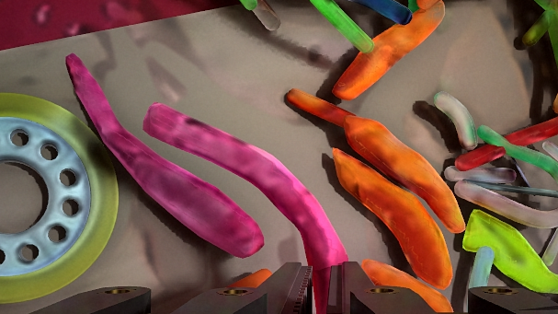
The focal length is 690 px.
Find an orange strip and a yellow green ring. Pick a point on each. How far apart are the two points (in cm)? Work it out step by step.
Orange strip: at (385, 147), depth ≈ 25.1 cm
Yellow green ring: at (25, 273), depth ≈ 21.8 cm
Difference in the image plane ≈ 12.3 cm
Depth difference = 25.1 - 21.8 = 3.3 cm
Total distance = √(difference in the image plane² + depth difference²) = √(12.3² + 3.3²) = 12.7 cm
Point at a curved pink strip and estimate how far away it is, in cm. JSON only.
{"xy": [257, 173], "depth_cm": 19.1}
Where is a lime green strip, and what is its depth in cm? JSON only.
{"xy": [532, 277], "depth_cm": 27.4}
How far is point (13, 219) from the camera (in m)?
0.224
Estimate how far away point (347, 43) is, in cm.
26.6
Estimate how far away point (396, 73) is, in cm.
27.2
